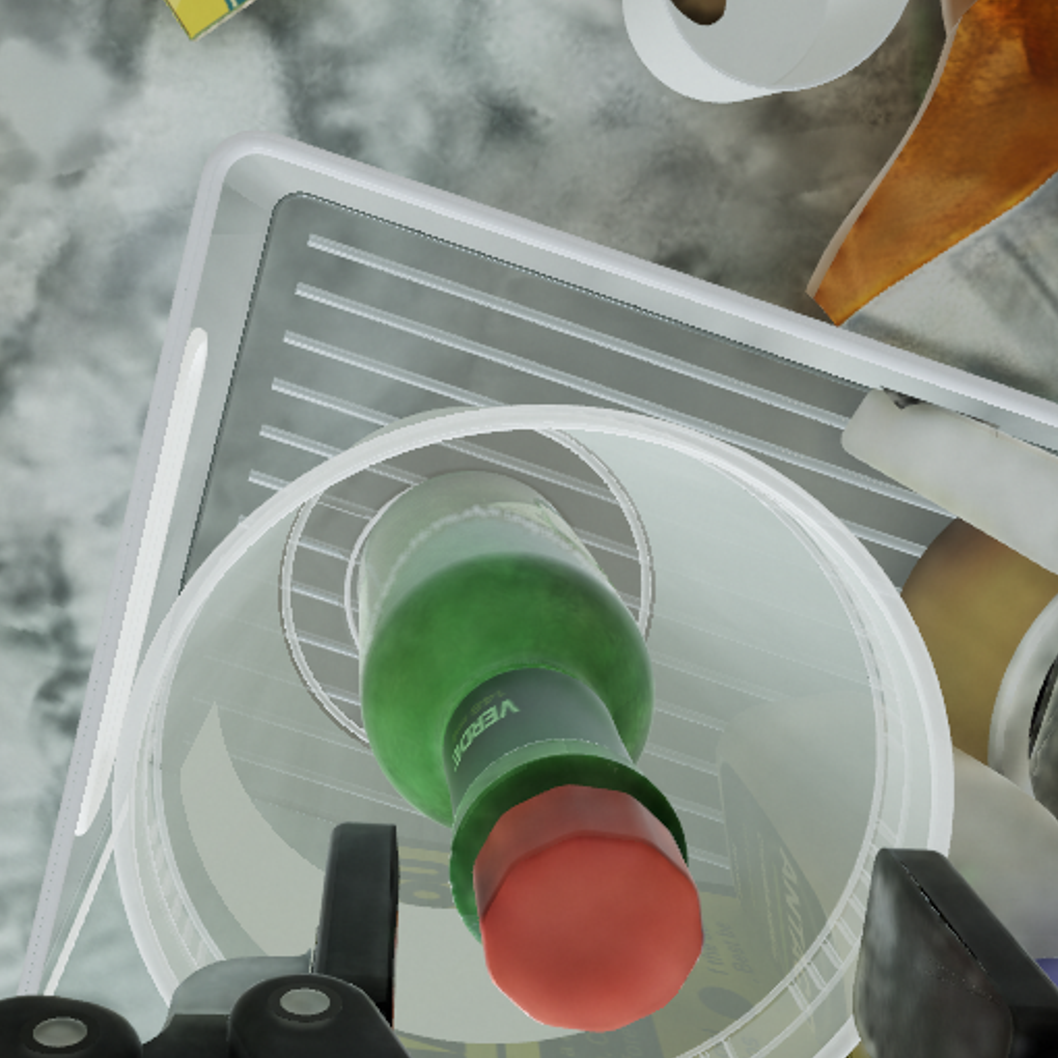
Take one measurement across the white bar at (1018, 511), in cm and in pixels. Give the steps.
Physical size ≈ 1.7 cm
Endpoints: (1003, 543), (1046, 452)
Size in the image = sqrt((1046 - 1003)^2 + (543 - 452)^2) = 101 px
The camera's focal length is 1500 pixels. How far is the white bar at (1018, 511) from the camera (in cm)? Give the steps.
Distance = focal length * physical size / size in the image = 1500 * 1.7 / 101 = 25.2 cm
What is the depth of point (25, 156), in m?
0.315
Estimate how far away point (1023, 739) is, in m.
0.282
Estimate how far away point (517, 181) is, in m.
0.317
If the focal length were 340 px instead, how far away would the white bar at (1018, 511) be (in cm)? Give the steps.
Distance = focal length * physical size / size in the image = 340 * 1.7 / 101 = 5.7 cm
